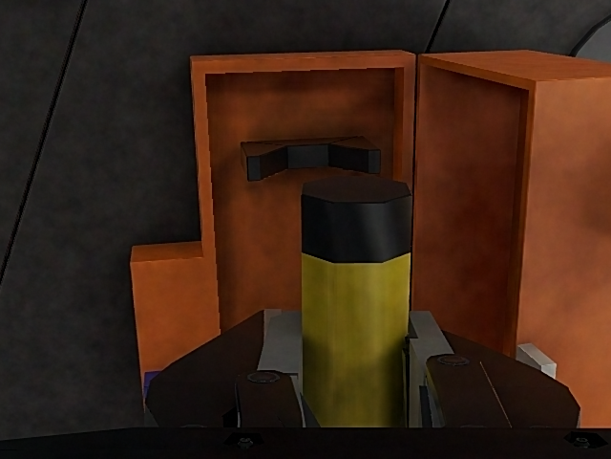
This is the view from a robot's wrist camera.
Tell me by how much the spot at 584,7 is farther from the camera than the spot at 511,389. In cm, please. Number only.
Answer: 9.4
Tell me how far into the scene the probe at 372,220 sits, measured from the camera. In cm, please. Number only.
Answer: 11.7
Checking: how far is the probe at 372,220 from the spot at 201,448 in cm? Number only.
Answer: 6.8
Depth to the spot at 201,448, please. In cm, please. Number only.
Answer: 5.3
